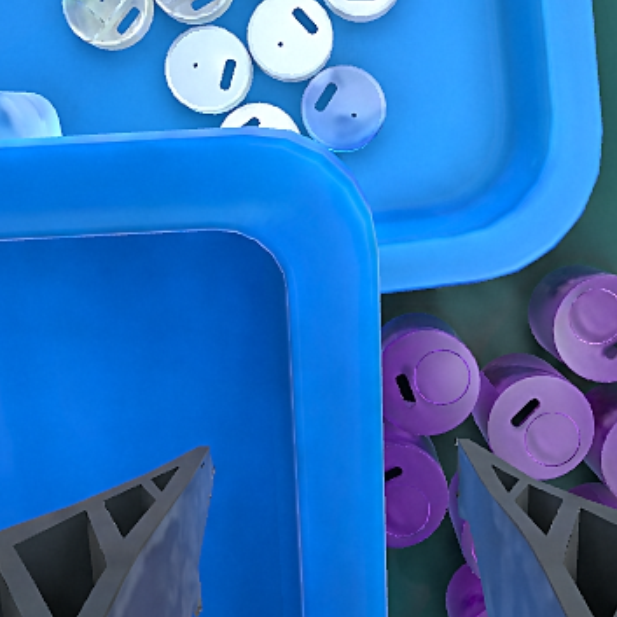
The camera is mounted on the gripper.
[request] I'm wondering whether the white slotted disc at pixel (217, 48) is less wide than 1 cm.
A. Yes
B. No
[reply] B
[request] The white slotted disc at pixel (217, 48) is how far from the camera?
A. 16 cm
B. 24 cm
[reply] B
